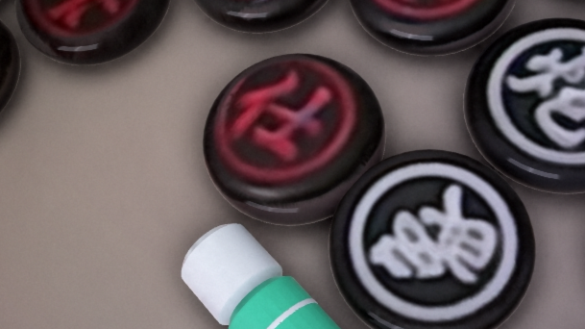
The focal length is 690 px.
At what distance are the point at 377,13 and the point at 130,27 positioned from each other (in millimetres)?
67

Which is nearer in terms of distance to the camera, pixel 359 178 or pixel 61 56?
pixel 359 178

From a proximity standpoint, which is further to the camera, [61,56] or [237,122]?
[61,56]

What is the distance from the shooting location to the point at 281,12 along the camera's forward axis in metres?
0.18

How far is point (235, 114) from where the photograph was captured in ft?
0.56

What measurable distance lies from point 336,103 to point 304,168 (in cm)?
1.9

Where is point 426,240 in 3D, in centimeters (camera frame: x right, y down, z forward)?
(2.9, 1.6, 14.9)

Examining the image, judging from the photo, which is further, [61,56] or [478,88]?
[61,56]

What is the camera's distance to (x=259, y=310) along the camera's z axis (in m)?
0.14

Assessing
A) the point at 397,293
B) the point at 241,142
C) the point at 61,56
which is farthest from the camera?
the point at 61,56

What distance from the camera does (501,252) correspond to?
145 millimetres

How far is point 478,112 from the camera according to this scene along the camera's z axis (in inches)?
6.29

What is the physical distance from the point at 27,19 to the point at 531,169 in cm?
13.9

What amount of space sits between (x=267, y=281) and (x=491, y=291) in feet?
0.15

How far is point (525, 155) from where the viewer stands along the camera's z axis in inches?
6.03

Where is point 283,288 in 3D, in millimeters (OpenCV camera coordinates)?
(-2, 26, 144)

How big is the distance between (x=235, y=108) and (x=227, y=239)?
0.04 meters

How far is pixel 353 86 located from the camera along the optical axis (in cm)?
16.8

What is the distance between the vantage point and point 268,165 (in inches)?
6.40

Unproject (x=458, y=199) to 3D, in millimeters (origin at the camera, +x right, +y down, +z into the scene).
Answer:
(37, 8, 151)

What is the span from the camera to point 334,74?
0.557 ft

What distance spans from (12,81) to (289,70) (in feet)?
0.26

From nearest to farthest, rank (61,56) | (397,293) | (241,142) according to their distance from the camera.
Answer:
(397,293)
(241,142)
(61,56)
